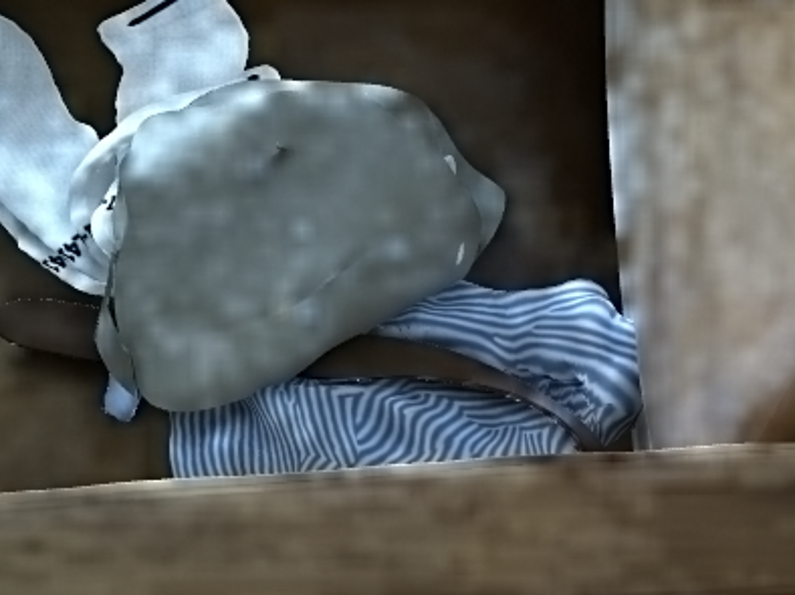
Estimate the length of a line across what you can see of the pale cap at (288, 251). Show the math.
True size ≈ 16.6 cm
Edge pixels: (198, 97), (341, 342)
Apparent size = √((341 - 198)² + (342 - 97)²) = 284 px
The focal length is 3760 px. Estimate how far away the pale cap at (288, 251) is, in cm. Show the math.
Distance from the camera = focal length × true size / apparent size = 3760 × 16.6 / 284 = 219.8 cm
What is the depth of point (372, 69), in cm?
229.9
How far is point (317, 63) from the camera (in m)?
2.301
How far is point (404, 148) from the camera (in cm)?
214.1
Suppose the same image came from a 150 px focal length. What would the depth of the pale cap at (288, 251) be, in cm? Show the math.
Distance from the camera = focal length × true size / apparent size = 150 × 16.6 / 284 = 8.8 cm
